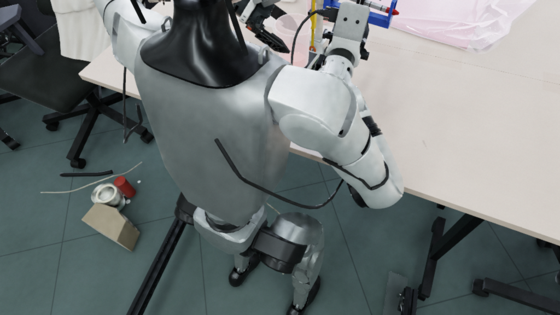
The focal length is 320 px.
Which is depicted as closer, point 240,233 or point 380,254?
point 240,233

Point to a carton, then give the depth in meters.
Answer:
(111,218), 1.321 meters

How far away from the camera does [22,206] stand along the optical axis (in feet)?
5.050

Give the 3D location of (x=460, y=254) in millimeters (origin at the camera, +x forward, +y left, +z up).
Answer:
(1294, -720, -386)

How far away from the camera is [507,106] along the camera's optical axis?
71.5cm

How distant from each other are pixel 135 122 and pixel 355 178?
1.511 m

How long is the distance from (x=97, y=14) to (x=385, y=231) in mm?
1476

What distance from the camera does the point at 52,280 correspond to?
1.335 metres

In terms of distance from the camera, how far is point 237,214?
51.2cm

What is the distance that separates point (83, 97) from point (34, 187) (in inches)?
24.01

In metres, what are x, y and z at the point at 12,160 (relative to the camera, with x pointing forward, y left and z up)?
(1.700, 1.405, -0.016)

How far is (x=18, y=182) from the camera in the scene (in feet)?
5.307

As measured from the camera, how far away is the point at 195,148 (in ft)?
1.438

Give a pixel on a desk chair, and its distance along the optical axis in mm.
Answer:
(12, 144), 1706 mm

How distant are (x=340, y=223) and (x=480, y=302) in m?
0.574

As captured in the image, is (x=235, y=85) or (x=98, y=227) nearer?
(x=235, y=85)

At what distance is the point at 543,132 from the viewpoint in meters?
0.672

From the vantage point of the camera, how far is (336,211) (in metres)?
1.428

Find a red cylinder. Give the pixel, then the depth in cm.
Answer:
[123,185], 144.8 cm

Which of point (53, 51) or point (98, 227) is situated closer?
point (98, 227)
